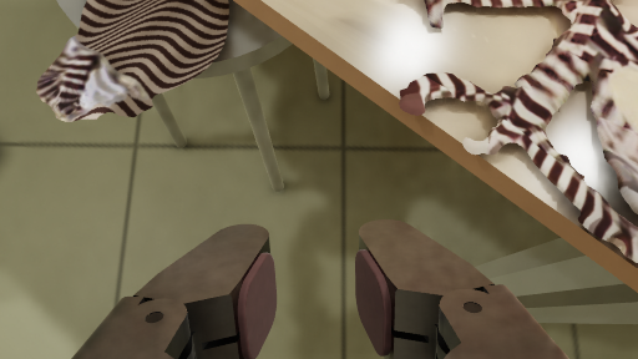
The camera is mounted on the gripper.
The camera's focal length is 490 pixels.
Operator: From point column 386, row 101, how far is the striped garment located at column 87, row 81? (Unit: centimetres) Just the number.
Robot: 32.0
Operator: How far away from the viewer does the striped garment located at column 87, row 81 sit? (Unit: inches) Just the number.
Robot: 18.6
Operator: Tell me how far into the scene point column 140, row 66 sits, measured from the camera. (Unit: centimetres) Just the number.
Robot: 47.7
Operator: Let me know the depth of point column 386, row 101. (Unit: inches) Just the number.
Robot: 11.8
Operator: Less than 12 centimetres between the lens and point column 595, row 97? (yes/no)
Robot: No.
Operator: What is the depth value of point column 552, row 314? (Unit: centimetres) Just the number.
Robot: 80.3
